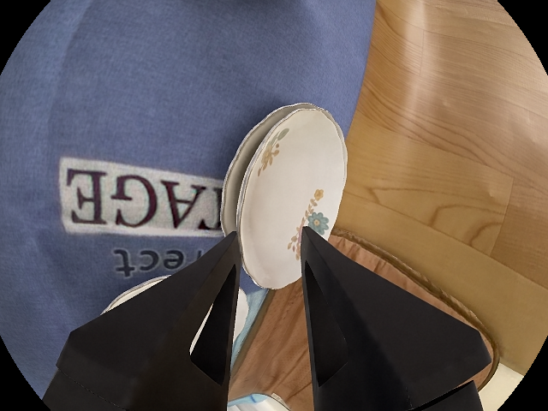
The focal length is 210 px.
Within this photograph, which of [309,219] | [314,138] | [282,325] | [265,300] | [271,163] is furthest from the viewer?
[282,325]

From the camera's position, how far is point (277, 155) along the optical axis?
116mm

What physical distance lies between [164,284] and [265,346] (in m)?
0.24

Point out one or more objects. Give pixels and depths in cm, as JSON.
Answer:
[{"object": "white floral plate", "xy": [306, 166], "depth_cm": 14.4}]

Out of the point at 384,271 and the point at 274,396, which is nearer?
the point at 384,271

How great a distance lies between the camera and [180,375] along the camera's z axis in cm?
2.8

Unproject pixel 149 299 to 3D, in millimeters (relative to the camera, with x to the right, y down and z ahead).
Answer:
(-26, 20, 36)

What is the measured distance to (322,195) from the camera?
0.547 ft

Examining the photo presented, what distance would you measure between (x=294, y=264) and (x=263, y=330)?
0.12 m

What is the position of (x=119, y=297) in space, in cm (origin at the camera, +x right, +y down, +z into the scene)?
(-7.4, 4.4, 7.4)

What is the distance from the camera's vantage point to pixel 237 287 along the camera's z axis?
0.271ft

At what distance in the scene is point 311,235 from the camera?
7.3cm

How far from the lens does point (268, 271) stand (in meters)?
0.12

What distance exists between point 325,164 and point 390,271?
0.15m

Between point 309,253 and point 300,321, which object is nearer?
point 309,253

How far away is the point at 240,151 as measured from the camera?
0.302 ft

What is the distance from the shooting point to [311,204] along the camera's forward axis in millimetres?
163

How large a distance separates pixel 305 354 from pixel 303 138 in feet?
0.96
